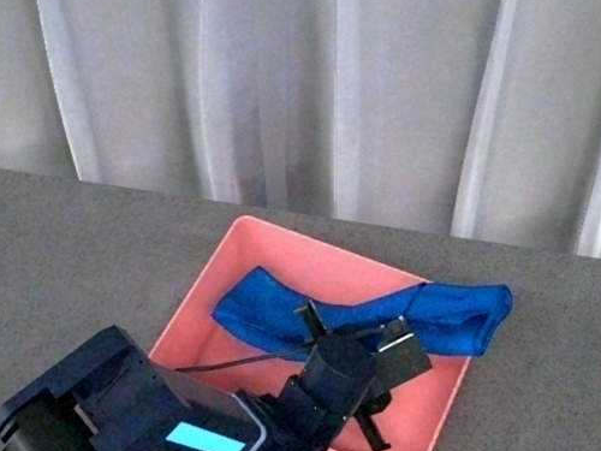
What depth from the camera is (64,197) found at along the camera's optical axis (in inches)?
56.88

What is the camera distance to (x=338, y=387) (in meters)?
0.976

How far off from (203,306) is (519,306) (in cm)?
38.0

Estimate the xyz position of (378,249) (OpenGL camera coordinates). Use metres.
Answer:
(0.097, -0.030, -1.389)

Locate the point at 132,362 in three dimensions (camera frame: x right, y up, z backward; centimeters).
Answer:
(-11.7, -9.6, -78.6)

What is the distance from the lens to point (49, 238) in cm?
140.3

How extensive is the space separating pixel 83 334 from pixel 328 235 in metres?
0.325

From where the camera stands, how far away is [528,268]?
136.9 cm

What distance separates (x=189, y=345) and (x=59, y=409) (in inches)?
19.48

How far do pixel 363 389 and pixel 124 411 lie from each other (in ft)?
0.956

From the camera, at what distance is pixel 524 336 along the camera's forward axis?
1308 mm

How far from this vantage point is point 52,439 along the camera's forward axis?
747 millimetres

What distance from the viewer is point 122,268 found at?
1.374m

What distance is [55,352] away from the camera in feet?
4.262

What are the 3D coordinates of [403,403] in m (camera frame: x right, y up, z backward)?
(0.116, -0.201, -1.250)

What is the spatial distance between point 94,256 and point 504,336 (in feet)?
1.672

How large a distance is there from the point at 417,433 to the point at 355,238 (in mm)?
282

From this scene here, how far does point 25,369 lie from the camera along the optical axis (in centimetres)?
128.5
